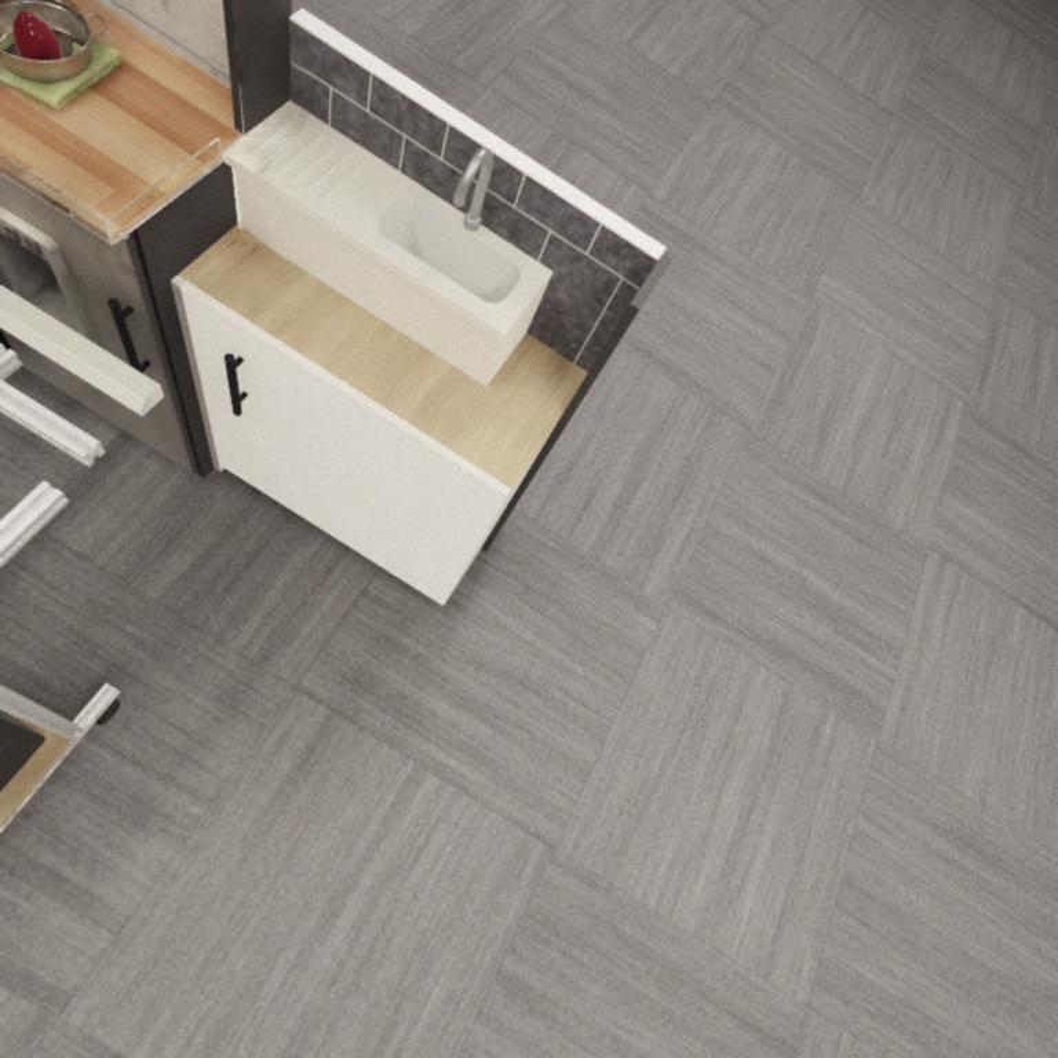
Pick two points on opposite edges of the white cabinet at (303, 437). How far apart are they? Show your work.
Real size: about 45.5 cm
Edges: (198, 370), (476, 547)
Size in pixels = sqrt((476 - 198)^2 + (547 - 370)^2) = 330 px
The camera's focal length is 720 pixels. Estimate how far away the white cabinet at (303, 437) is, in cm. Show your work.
Depth = focal length * real size / size in pixels = 720 * 45.5 / 330 = 99.3 cm
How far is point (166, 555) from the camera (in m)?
1.197
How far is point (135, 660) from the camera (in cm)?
112.4
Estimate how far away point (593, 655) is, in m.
1.340
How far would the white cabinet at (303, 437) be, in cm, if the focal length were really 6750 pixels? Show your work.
Depth = focal length * real size / size in pixels = 6750 * 45.5 / 330 = 930.7 cm
